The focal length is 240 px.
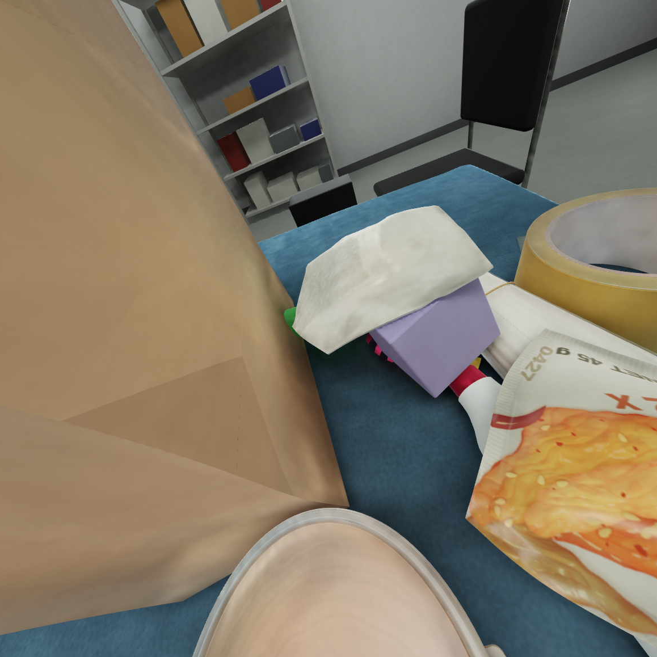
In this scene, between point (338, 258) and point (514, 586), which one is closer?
point (514, 586)

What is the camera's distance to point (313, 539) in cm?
8.0

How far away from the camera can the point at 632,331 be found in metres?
0.118

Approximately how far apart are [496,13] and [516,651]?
1214 mm

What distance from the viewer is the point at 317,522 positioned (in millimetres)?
83

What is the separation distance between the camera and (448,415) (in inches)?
5.60

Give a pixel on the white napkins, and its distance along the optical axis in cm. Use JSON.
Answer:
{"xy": [340, 304], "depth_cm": 13.7}

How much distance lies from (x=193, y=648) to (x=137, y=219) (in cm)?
19.0

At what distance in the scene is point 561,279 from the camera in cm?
12.6

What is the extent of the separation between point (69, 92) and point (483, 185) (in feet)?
1.261

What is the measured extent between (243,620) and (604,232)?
0.280 m

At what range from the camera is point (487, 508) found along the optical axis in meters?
0.079

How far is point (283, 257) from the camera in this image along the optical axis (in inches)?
14.31

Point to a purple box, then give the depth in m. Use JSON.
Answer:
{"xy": [463, 336], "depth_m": 0.115}

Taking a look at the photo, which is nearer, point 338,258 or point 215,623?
point 215,623

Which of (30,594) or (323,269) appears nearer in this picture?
(30,594)

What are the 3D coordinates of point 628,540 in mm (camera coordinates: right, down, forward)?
(77, 54, 59)

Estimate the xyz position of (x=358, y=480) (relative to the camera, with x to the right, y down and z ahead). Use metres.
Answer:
(0.018, 0.088, 0.137)

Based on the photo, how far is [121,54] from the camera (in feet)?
0.348
